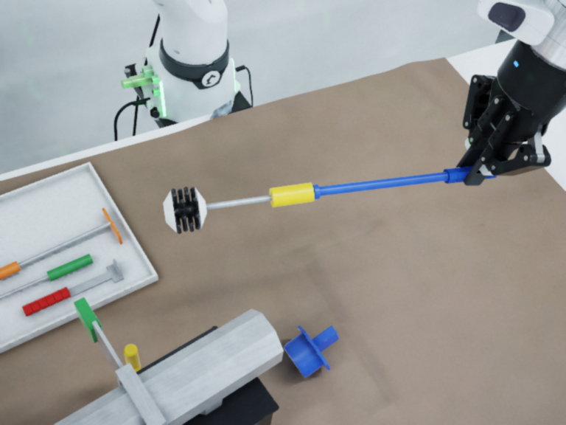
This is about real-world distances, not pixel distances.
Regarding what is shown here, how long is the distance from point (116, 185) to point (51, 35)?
2.233 ft

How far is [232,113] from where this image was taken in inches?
44.39

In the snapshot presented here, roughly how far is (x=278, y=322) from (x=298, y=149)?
315 mm

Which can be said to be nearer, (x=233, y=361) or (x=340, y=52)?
(x=233, y=361)

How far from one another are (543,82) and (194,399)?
1.445 ft

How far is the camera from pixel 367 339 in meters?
0.90

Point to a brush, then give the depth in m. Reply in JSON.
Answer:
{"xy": [177, 209], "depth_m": 0.662}

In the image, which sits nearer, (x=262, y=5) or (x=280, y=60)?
(x=262, y=5)

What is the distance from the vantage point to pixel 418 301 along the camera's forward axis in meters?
0.94

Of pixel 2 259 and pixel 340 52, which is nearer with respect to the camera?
pixel 2 259

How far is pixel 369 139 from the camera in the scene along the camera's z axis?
44.24 inches

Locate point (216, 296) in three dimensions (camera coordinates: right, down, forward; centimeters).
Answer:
(-9.1, 11.5, 91.9)

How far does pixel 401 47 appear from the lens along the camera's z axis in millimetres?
2117

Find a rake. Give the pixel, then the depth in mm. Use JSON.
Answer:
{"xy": [6, 268], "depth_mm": 893}

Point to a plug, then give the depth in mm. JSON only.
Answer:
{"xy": [302, 344], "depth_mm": 829}

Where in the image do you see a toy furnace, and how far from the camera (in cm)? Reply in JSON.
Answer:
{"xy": [233, 395], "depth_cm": 71.2}

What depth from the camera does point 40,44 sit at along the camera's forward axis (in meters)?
1.53

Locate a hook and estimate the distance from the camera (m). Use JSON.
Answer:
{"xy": [69, 268], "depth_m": 0.906}

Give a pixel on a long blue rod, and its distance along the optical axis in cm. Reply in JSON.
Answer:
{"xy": [461, 175], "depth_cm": 74.4}

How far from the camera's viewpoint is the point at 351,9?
189.1 centimetres

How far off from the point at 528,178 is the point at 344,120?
1.045 ft

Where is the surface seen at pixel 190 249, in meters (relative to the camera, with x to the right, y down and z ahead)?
(-0.132, 0.053, 0.961)

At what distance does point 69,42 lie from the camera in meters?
1.56
